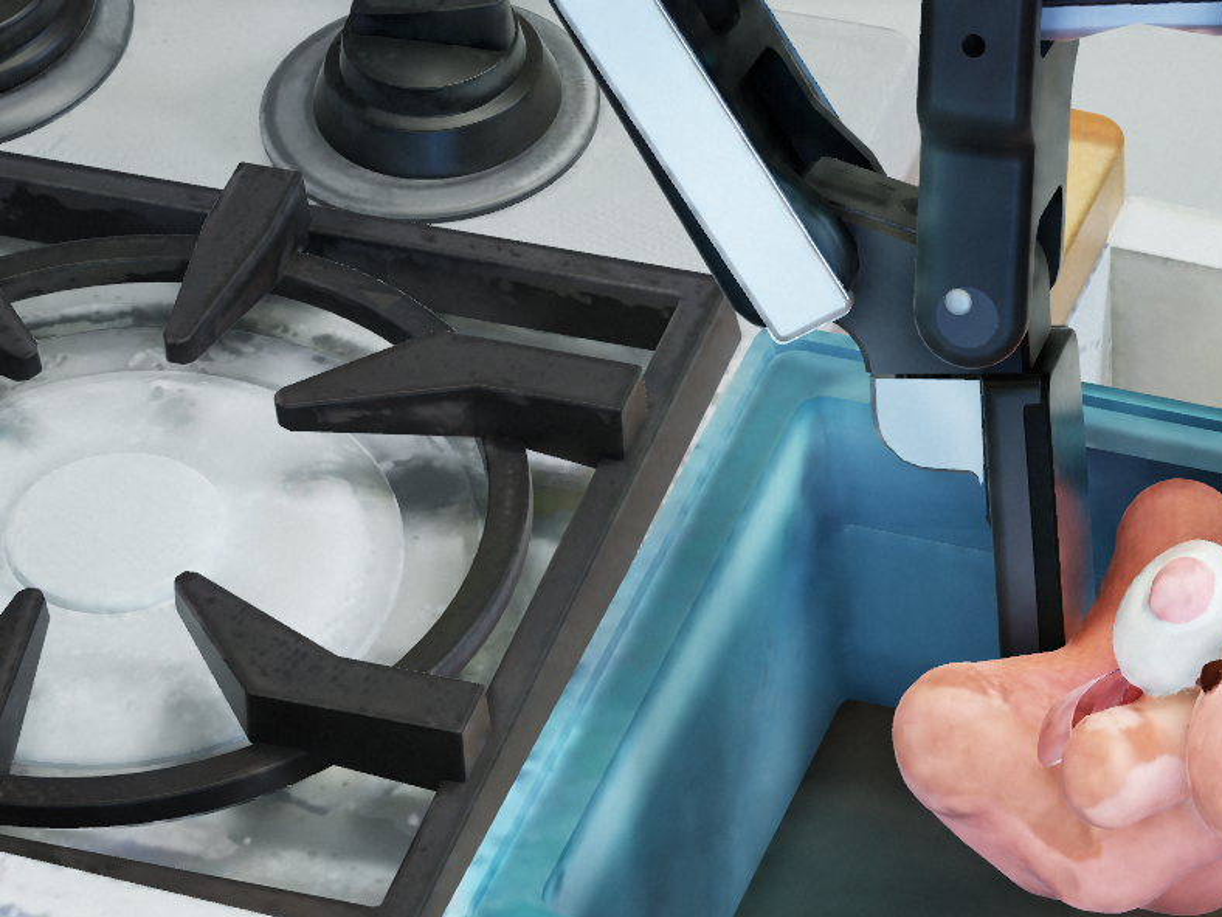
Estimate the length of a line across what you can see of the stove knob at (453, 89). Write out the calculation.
Physical span ≈ 3.7 cm
Edges: (313, 89), (562, 89)
Span in pixels = 562 - 313 = 249 px
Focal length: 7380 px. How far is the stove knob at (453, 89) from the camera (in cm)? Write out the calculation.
Depth = focal length · physical span / span in pixels = 7380 · 3.7 / 249 = 109.7 cm
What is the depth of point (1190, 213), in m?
1.117
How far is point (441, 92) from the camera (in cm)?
107.6
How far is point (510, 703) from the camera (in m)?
0.992
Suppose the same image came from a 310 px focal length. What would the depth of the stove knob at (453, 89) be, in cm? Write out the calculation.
Depth = focal length · physical span / span in pixels = 310 · 3.7 / 249 = 4.6 cm
